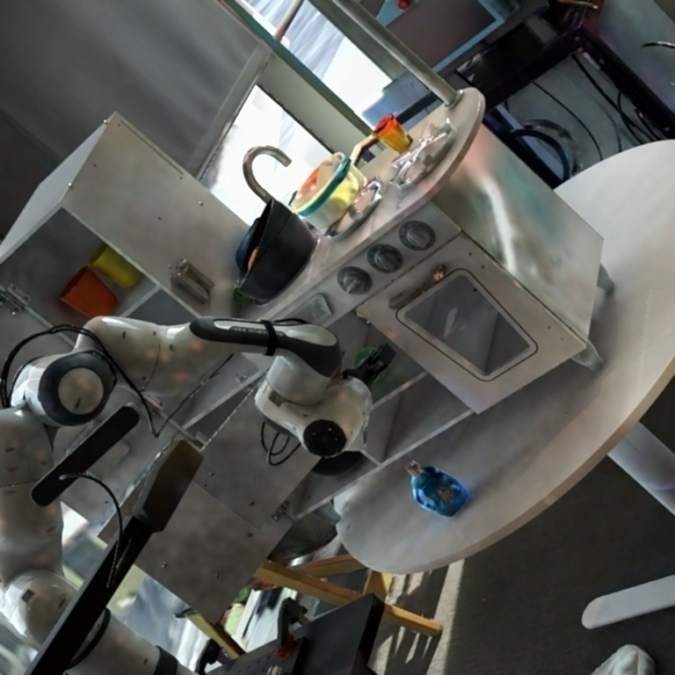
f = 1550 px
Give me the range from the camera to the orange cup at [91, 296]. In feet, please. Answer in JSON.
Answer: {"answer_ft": 9.1}
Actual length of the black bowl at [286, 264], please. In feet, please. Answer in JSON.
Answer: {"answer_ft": 0.5}
